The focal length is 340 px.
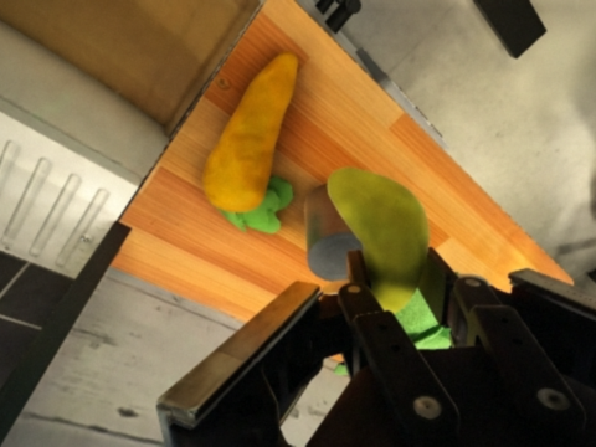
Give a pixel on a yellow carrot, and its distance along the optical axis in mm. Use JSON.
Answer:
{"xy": [243, 137], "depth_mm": 206}

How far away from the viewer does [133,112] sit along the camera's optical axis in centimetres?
31.9

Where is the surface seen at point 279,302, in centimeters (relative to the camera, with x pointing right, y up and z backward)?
(-0.5, -2.5, -10.9)

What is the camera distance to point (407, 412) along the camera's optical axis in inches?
2.53

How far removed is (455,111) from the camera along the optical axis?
797 millimetres

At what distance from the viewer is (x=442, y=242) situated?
0.964 feet

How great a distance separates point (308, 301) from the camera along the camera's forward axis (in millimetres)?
112

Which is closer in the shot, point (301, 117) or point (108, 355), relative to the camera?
point (301, 117)

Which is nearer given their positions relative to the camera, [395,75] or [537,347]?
[537,347]

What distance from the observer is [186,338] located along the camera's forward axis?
11.99 inches

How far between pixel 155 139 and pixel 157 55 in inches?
2.65

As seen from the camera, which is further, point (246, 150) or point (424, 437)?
point (246, 150)

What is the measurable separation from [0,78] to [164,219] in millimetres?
133

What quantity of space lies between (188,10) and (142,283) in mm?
220

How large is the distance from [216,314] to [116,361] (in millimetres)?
95

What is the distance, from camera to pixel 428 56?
0.72 meters

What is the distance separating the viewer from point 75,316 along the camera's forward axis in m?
0.22

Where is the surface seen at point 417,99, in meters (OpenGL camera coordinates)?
(0.283, 0.290, -0.782)
